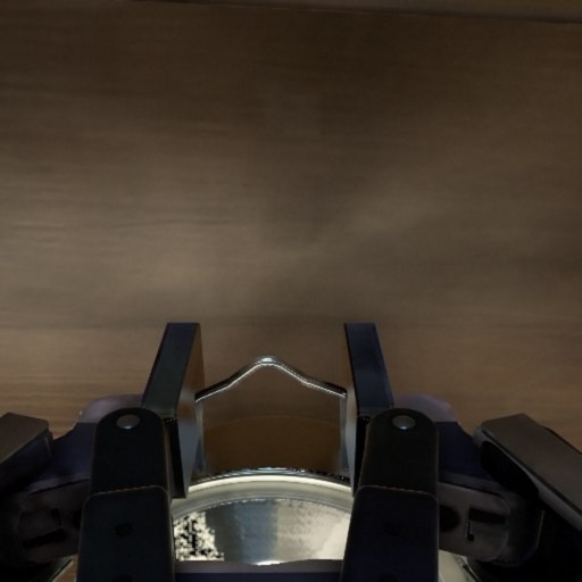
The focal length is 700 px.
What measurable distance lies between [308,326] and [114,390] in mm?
66

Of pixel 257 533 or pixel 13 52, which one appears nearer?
pixel 257 533

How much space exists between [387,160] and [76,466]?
0.382 feet

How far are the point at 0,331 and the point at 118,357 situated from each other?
1.44 inches

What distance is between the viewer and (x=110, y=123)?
0.188 meters

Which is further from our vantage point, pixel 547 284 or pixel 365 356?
pixel 547 284

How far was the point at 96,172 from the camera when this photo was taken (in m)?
0.194

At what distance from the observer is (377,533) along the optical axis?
0.092 m

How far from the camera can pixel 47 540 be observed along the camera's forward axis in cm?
11.8

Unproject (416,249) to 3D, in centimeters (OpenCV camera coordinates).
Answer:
(3.6, -1.2, 20.3)

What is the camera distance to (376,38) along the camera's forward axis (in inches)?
7.02

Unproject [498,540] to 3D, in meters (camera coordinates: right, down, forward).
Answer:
(0.035, 0.042, 0.117)

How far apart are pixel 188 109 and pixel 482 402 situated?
0.128 metres

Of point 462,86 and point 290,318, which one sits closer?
point 462,86

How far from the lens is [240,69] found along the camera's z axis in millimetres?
182

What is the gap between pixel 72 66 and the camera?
18.2 cm

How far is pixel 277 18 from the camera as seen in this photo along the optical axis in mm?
176

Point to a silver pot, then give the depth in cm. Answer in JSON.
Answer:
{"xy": [293, 434], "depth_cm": 17.2}
